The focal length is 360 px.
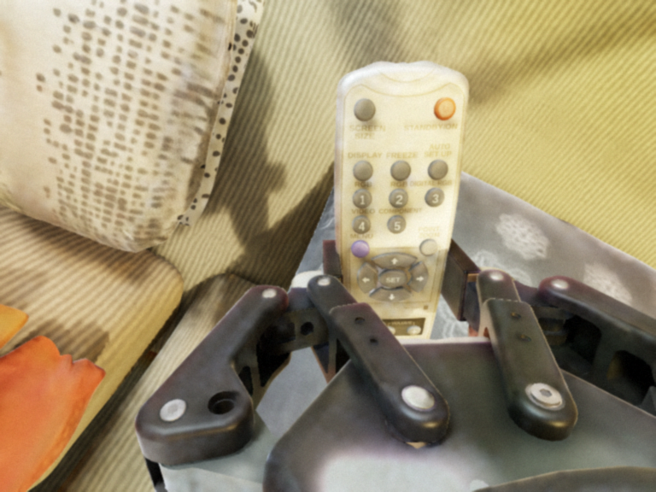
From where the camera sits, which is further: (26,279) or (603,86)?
(603,86)

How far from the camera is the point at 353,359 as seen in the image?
3.37 inches

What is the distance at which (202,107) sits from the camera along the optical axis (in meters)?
0.258

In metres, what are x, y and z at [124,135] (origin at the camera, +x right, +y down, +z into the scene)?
(-0.138, -0.075, 0.244)

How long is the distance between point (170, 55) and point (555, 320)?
254mm

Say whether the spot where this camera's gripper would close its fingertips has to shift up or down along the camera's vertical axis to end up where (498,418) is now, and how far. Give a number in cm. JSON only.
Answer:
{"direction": "down", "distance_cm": 3.1}

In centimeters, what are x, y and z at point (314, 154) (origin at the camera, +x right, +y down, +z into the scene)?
(-1.5, -10.2, 39.9)

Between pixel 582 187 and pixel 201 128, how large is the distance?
39.1 centimetres

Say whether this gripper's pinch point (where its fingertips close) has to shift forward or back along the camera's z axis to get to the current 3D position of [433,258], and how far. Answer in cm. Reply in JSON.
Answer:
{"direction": "back", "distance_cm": 2.2}

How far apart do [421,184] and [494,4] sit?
0.969 feet

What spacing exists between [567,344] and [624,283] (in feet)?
1.044

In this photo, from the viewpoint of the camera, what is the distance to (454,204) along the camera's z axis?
0.138 meters

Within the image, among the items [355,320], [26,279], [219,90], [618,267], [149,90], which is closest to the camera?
[355,320]

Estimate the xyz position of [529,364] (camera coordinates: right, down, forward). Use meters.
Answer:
(0.045, 0.026, 0.080)

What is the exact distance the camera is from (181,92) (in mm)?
243

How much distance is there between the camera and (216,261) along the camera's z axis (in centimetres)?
45.9

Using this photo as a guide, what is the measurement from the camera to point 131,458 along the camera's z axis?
0.312 metres

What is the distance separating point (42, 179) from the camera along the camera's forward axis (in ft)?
0.857

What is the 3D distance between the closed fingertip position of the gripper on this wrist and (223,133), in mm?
229

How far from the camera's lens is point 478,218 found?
334 millimetres

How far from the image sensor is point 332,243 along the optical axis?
0.157 m

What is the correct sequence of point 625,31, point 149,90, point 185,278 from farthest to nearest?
point 185,278 → point 625,31 → point 149,90

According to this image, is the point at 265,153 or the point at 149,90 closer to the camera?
the point at 149,90

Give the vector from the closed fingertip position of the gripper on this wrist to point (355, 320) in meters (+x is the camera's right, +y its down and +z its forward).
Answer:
(-0.019, 0.016, -0.075)

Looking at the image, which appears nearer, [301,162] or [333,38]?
[333,38]

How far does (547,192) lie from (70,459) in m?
0.632
